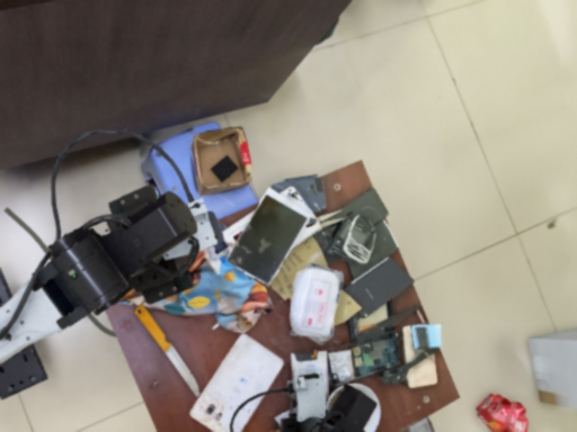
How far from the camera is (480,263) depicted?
161.0cm

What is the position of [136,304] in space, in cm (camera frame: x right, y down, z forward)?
(-27.5, 16.1, 120.2)

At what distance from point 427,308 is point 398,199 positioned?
266mm

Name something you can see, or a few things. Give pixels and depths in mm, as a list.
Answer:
- yellow handled knife (184, 372): 1222 mm
- screen (273, 233): 1278 mm

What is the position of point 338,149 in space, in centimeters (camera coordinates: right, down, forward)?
(11.7, -15.7, 154.6)

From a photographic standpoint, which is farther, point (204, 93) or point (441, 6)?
point (441, 6)

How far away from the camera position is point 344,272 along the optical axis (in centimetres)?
134.4

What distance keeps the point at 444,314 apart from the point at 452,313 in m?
0.02

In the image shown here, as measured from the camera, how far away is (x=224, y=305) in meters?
1.25

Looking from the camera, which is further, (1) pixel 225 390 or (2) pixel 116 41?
(1) pixel 225 390

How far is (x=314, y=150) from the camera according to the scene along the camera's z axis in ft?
5.02

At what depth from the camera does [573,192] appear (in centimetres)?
171.8

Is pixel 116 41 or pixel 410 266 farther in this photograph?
pixel 410 266

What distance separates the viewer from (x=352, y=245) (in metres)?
1.32

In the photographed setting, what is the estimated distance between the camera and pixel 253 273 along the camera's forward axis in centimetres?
125.1

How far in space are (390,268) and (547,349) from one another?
19.26 inches

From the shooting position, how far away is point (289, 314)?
130.0cm

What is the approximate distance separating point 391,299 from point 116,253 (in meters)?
0.77
